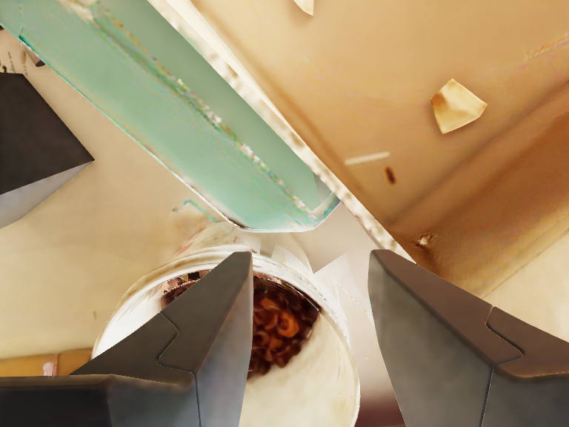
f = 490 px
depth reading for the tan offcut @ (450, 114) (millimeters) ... 191
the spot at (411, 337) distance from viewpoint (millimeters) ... 83
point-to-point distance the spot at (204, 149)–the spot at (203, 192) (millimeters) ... 18
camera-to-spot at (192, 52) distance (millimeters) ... 192
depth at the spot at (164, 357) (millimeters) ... 61
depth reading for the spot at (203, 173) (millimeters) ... 203
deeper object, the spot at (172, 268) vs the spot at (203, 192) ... spot at (172, 268)
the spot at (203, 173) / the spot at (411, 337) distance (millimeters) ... 138
